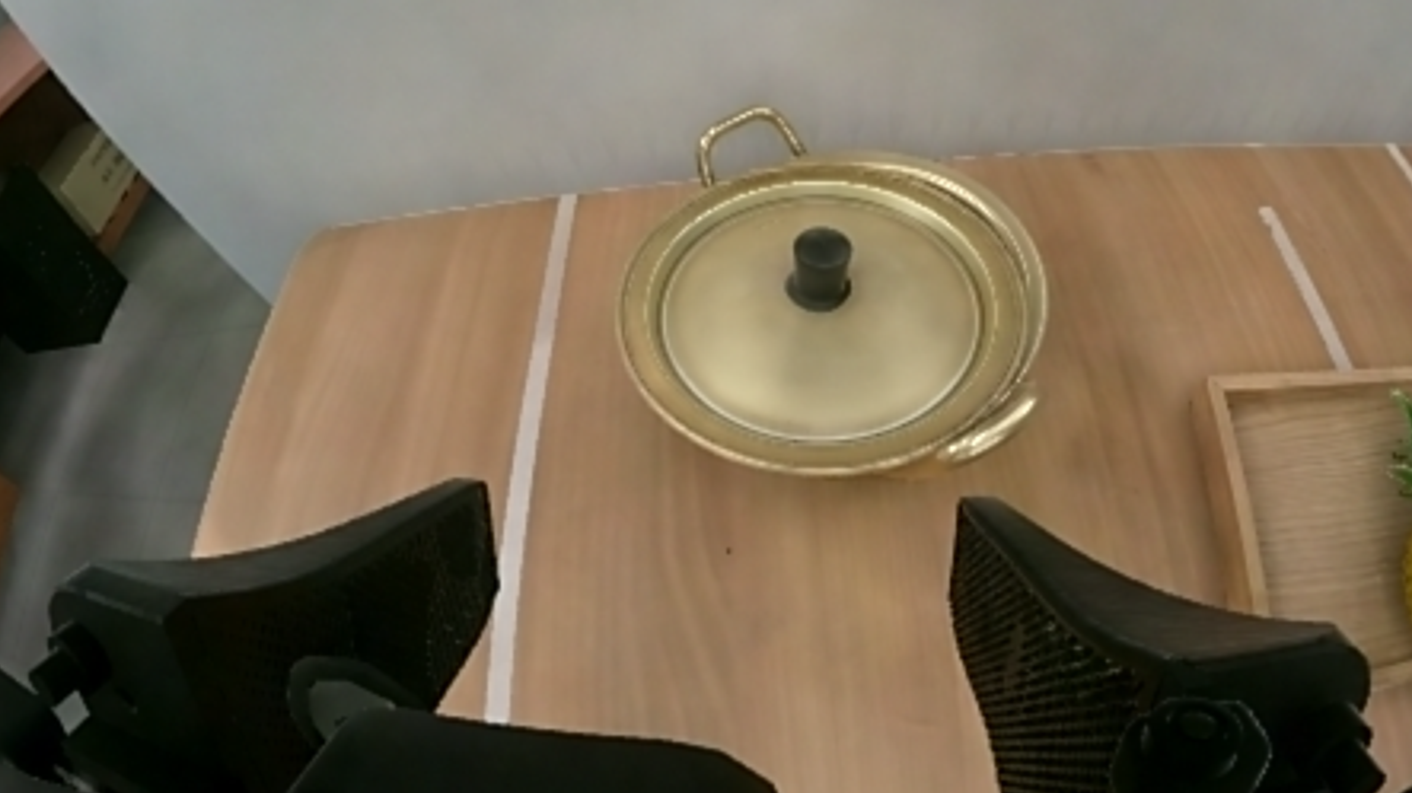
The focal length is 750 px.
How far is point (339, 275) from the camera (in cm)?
45.3
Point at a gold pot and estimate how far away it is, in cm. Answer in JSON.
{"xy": [1011, 240], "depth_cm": 31.9}
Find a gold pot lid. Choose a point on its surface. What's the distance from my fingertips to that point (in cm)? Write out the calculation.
Where the fingertips would meet: at (723, 542), depth ≈ 11.7 cm
Gold pot lid: at (779, 374), depth ≈ 27.7 cm
Forward = object depth − fingertip depth = 27.7 − 11.7 = 16.0 cm
Right of the fingertips ≈ 1.1 cm
Down from the fingertips ≈ -1.1 cm
Straight-line distance = √(forward² + right² + down²) = √(16.0² + 1.1² + (-1.1)²) = 16.1 cm
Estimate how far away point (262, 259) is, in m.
0.51
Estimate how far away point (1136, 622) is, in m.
0.06
